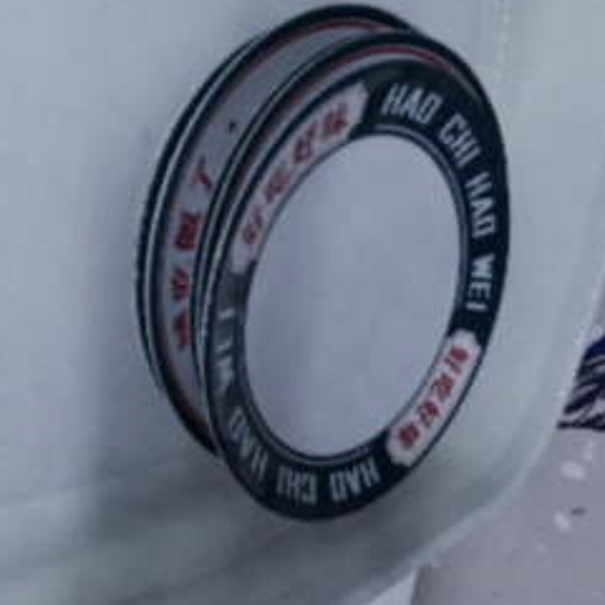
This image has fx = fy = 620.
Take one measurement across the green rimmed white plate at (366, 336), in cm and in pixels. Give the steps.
Physical size ≈ 17.2 cm
Edges: (279, 515), (430, 63)
Size in pixels = √((430 - 279)² + (515 - 63)²) = 477 px
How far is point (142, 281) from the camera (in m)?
0.198
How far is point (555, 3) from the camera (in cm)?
31.4
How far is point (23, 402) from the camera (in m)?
0.211
